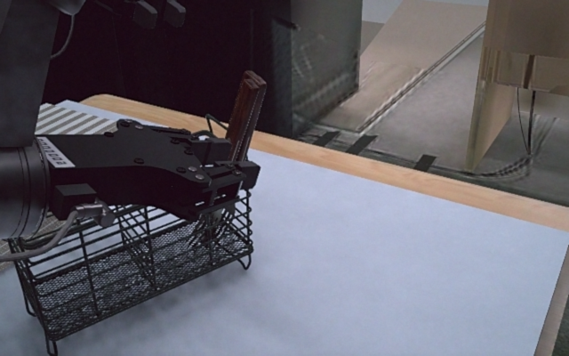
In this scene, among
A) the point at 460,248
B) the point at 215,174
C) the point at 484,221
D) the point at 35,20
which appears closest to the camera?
the point at 35,20

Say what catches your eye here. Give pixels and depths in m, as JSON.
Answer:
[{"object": "wooden handled utensil", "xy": [241, 111], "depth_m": 0.509}, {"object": "wire cutlery basket", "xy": [33, 293], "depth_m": 0.489}]

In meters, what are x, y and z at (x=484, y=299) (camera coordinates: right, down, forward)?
(0.190, 0.115, 0.581)

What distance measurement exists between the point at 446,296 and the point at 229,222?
219 millimetres

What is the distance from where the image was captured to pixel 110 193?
13.30 inches

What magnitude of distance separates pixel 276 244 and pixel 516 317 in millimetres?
249

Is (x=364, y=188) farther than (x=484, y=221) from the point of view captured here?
Yes

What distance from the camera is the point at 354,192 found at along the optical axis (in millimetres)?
750

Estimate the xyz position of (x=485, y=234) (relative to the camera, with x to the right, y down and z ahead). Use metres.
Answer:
(0.220, 0.062, 0.671)

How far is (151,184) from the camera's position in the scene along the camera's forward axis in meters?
0.351

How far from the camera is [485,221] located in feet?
2.272

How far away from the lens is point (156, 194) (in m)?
0.354

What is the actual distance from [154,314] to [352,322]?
184 millimetres

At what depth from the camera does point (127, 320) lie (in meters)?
0.566

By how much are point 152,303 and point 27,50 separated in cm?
35.8

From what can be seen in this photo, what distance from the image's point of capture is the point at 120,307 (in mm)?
535

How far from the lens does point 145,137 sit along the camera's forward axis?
0.383m

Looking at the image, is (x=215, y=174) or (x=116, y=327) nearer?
(x=215, y=174)
